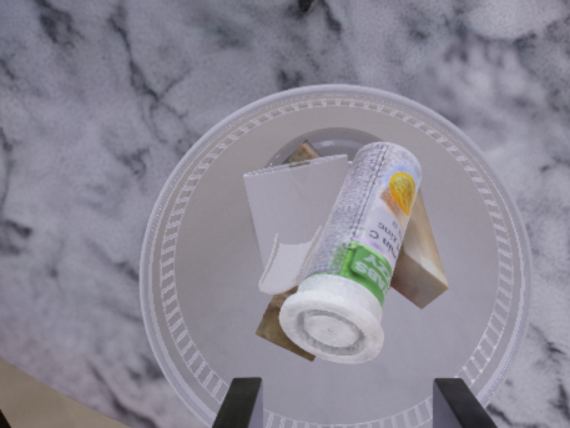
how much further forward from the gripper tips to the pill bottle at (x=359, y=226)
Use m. 0.07 metres from the fingertips.
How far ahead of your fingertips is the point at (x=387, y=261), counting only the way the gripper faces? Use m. Still 0.07 metres.
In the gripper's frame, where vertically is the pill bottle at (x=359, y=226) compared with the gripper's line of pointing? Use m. Around 0.04 metres up, I think.
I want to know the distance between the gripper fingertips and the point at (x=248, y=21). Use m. 0.21 metres.
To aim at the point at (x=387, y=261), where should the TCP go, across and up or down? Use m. Jog 0.02 metres right and 0.03 metres up.
